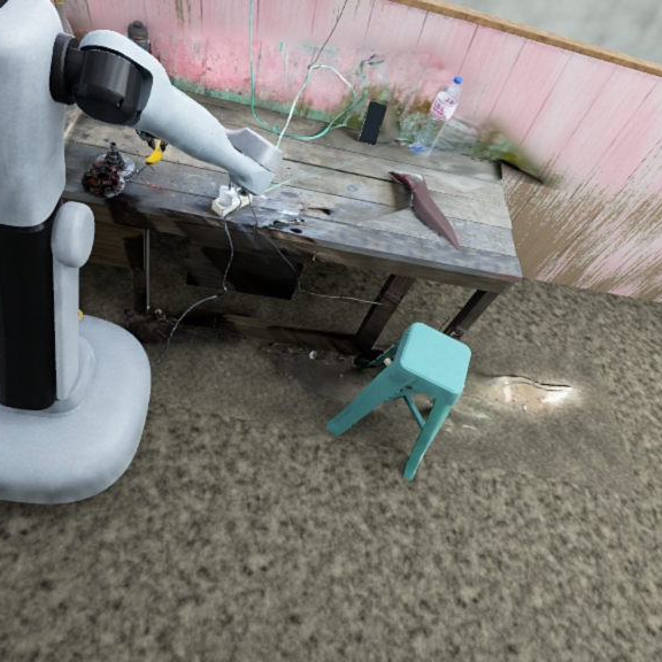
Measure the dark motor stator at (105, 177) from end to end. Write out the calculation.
True span ≈ 10.5 cm
Edge pixels: (89, 194), (115, 169)
Span in pixels = √((115 − 89)² + (194 − 169)²) = 36 px
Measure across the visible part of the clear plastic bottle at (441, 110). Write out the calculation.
True span ≈ 28.9 cm
Edge pixels: (418, 156), (455, 84)
Span in pixels = √((455 − 418)² + (156 − 84)²) = 81 px
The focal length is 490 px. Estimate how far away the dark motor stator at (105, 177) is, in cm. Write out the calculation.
Depth = focal length × true span / span in pixels = 490 × 10.5 / 36 = 142.9 cm
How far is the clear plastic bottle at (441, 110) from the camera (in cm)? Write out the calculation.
Depth = focal length × true span / span in pixels = 490 × 28.9 / 81 = 174.8 cm
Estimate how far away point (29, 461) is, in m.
1.265
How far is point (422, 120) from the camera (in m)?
1.947
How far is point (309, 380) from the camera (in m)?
1.957
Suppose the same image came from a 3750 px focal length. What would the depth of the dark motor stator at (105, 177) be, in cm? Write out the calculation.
Depth = focal length × true span / span in pixels = 3750 × 10.5 / 36 = 1093.8 cm
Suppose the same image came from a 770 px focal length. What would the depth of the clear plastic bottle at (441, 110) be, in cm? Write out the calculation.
Depth = focal length × true span / span in pixels = 770 × 28.9 / 81 = 274.7 cm
